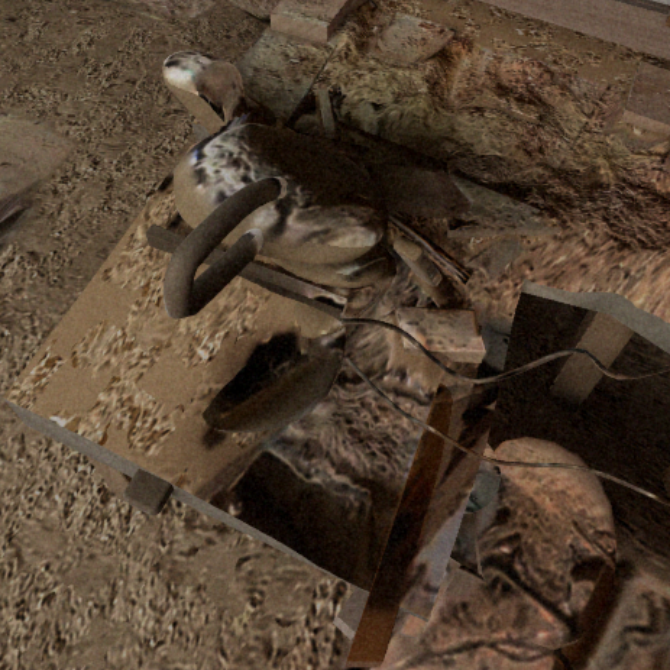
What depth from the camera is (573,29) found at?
130.6 cm

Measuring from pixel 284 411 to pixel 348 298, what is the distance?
179 mm

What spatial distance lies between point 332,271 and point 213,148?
0.717 feet

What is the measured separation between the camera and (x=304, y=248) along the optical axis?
31.48 inches

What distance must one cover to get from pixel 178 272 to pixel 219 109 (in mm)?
326

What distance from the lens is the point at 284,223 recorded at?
80.2 centimetres

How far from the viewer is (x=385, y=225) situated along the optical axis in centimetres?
82.6

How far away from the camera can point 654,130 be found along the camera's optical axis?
119.6 centimetres

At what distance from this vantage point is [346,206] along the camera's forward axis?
0.82 m

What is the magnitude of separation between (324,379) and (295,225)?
0.25m

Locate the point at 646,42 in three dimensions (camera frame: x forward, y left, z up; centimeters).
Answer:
(126.5, -59.8, 56.3)

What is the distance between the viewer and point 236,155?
0.84 meters

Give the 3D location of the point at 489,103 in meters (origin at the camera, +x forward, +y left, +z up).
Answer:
(1.227, -0.286, 0.430)

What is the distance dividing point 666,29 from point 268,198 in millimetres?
937

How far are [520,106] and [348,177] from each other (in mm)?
529

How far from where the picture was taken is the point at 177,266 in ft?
2.10

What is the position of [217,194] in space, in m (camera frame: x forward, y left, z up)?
(0.812, 0.142, 0.171)

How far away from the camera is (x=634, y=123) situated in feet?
3.95
